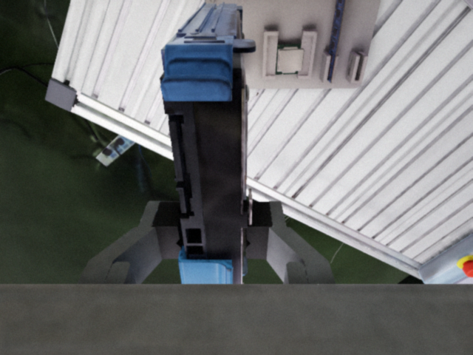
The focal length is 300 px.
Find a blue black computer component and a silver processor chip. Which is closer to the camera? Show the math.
Blue black computer component: pixel (215, 97), depth ≈ 7.2 cm
Silver processor chip: pixel (287, 63), depth ≈ 38.9 cm
Compare the depths: 7.2 < 38.9
Answer: blue black computer component
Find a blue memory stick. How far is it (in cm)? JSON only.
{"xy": [335, 41], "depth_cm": 36.5}
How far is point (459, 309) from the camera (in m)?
0.073
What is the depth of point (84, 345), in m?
0.067
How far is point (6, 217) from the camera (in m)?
1.651
